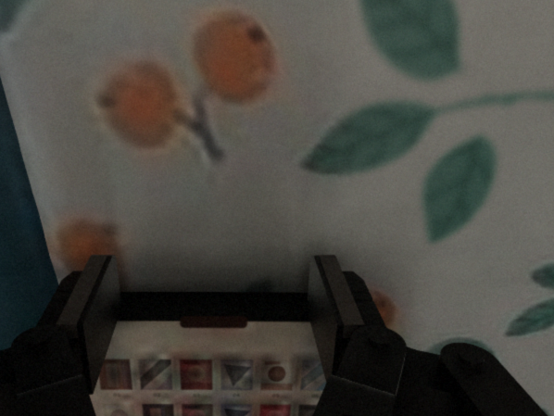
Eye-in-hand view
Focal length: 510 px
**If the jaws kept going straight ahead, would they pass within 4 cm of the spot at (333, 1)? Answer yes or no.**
No.

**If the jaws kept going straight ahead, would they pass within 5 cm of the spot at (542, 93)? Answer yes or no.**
No.

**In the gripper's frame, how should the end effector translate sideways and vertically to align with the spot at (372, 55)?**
Right 4.4 cm, then up 6.7 cm.

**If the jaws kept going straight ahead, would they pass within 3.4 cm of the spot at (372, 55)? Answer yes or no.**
No.

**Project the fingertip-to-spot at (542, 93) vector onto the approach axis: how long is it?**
Roughly 1.0 cm.

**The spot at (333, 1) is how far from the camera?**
Roughly 13.5 cm.

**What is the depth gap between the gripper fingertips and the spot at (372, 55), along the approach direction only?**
Roughly 1.0 cm.

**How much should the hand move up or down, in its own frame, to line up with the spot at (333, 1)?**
Up 8.1 cm.

